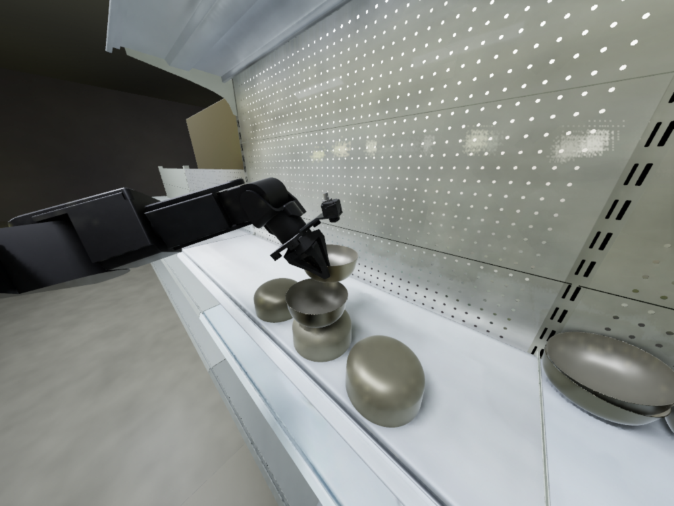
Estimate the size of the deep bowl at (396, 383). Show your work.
Real span: about 12.1 cm
Opposite edges: (345, 381), (425, 381)
Apparent span = 425 - 345 = 80 px
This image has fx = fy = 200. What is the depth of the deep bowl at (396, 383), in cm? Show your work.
Depth = focal length * real span / apparent span = 200 * 12.1 / 80 = 30.2 cm
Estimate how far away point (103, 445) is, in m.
0.931
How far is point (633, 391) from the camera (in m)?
0.296
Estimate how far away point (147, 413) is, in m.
1.052
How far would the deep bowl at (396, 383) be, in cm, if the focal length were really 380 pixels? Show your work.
Depth = focal length * real span / apparent span = 380 * 12.1 / 80 = 57.5 cm
